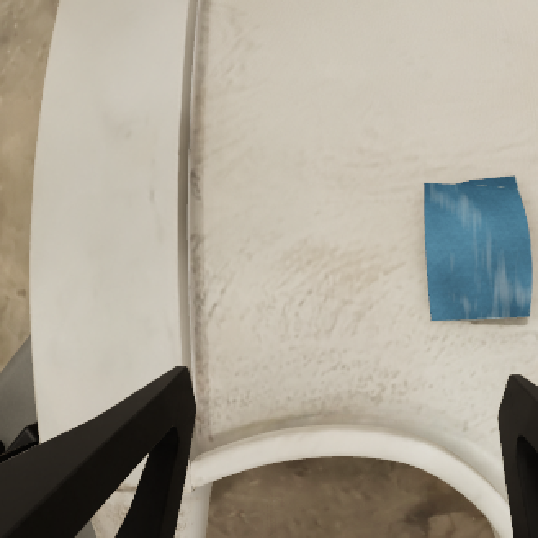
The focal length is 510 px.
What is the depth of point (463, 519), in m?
1.100
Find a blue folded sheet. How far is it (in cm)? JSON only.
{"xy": [475, 229], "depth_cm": 24.9}
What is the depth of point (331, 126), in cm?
26.0
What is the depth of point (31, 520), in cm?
5.1
